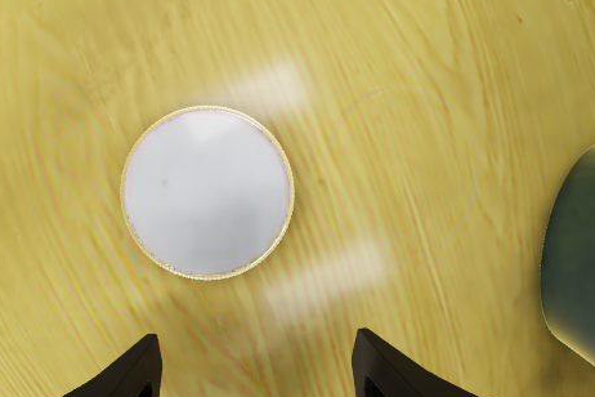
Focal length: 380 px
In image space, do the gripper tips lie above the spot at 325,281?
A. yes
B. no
B.

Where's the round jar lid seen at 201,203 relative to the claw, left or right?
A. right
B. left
B.

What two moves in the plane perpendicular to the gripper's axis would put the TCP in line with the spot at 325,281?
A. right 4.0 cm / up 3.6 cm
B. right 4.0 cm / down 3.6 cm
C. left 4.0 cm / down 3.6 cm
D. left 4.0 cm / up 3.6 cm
B.

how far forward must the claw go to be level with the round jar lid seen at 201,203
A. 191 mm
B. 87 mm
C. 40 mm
B.

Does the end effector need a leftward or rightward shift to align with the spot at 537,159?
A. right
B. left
A.

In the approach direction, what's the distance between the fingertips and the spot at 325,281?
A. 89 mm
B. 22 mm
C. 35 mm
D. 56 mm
A.

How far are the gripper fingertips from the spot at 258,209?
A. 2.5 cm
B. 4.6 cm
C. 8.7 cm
C.

